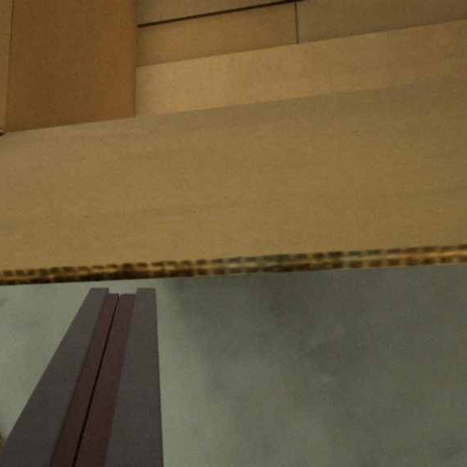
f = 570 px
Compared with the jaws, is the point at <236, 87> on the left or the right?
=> Right.
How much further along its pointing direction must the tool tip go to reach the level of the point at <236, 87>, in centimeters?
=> 39.9 cm.
